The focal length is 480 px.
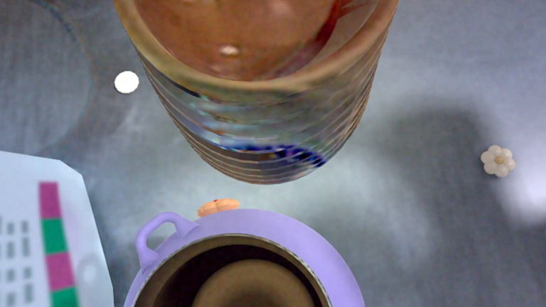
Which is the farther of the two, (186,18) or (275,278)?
(275,278)

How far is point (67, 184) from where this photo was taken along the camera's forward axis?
0.861 feet

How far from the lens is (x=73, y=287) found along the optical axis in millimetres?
247

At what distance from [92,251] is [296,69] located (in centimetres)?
15.5

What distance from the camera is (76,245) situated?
10.10 inches

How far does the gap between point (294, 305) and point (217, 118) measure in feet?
0.45

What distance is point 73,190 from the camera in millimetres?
265

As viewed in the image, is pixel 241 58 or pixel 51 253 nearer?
pixel 241 58

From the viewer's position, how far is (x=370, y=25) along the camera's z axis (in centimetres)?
17.3

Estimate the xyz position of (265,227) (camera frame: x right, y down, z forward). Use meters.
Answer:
(-0.003, 0.029, 0.190)

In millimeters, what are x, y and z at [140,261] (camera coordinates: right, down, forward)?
(-53, 43, 193)

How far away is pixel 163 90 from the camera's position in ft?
0.64

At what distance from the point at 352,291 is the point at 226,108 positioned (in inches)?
3.47

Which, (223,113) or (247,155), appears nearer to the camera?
(223,113)

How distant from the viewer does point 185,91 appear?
0.17 meters

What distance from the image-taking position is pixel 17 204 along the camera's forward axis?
233 mm

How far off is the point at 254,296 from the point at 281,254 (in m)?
0.11

